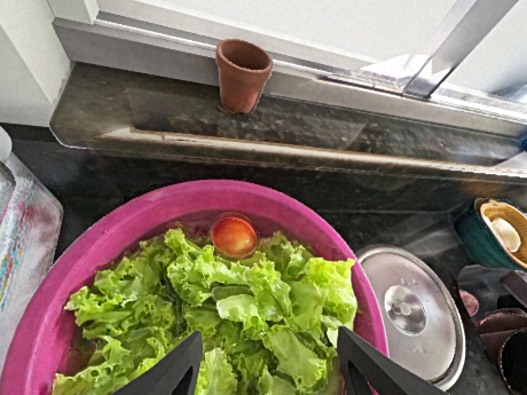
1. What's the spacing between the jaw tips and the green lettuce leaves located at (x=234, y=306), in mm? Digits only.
97
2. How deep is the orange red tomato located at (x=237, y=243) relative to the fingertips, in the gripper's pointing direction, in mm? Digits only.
137
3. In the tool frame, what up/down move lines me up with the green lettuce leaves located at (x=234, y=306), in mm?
down: 43
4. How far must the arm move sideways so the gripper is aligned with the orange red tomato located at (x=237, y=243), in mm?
left: 33
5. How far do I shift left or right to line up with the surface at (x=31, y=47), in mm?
left: 184
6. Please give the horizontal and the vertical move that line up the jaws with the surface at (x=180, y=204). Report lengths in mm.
left: 97; up: 39
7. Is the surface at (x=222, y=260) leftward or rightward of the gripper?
left
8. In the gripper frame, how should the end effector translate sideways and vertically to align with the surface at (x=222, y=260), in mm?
left: 50; down: 20
